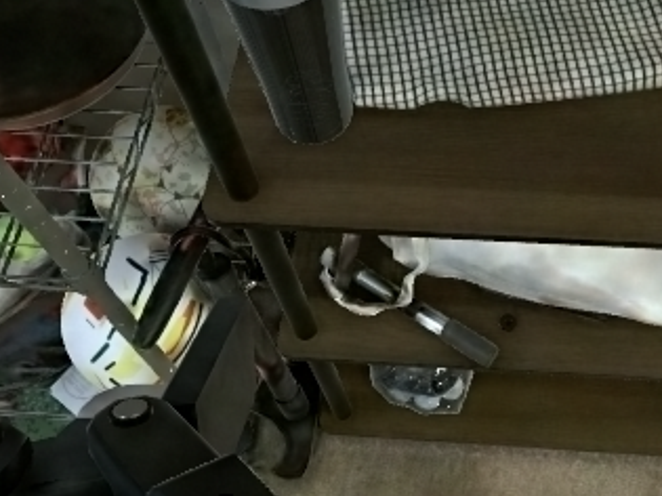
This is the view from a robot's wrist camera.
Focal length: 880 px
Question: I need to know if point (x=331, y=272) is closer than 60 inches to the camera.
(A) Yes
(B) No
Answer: (A)

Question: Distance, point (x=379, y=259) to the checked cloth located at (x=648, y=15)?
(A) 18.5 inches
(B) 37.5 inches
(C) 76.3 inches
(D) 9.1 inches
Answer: (A)

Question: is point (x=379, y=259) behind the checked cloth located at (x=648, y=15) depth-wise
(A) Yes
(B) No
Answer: (A)

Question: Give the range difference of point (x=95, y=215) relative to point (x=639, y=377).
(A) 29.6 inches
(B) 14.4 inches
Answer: (B)

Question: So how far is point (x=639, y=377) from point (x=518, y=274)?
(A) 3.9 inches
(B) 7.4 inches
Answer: (B)

